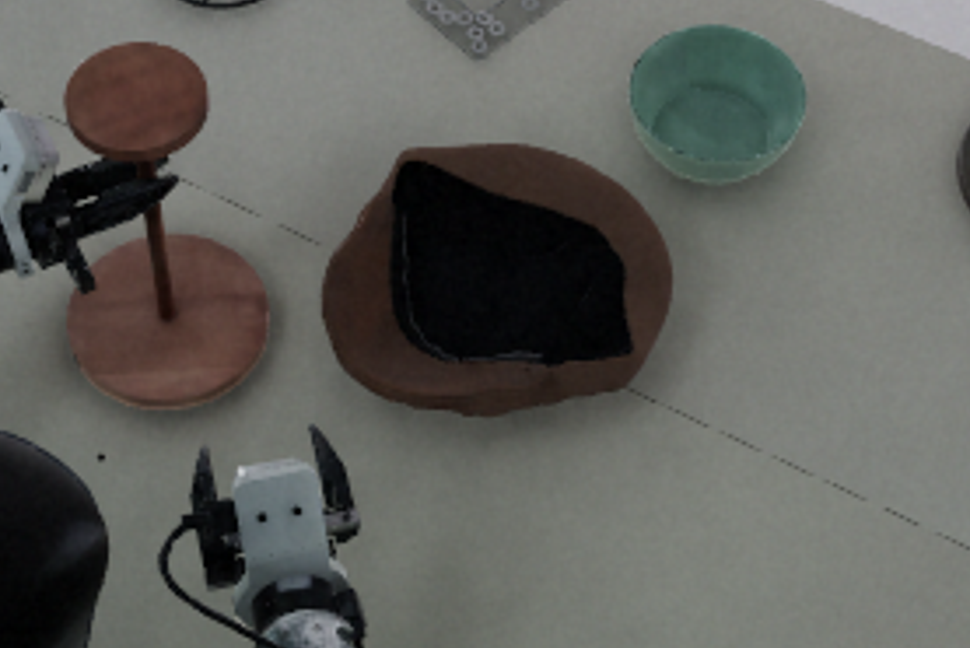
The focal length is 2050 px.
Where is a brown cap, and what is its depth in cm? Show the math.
Location: (467, 260)
Edge pixels: (322, 280), (671, 280)
Apparent size = 671 - 322 = 349 px
Actual size ≈ 24.1 cm
Depth = focal length × actual size / apparent size = 2050 × 24.1 / 349 = 141.6 cm
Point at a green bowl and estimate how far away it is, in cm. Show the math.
Location: (681, 106)
Edge pixels: (630, 105), (804, 105)
Apparent size = 804 - 630 = 174 px
Actual size ≈ 12.9 cm
Depth = focal length × actual size / apparent size = 2050 × 12.9 / 174 = 152.0 cm
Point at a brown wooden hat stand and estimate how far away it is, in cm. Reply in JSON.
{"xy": [141, 334], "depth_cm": 145.6}
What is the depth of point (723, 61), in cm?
157.0
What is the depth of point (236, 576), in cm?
120.6
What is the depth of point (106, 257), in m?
1.50
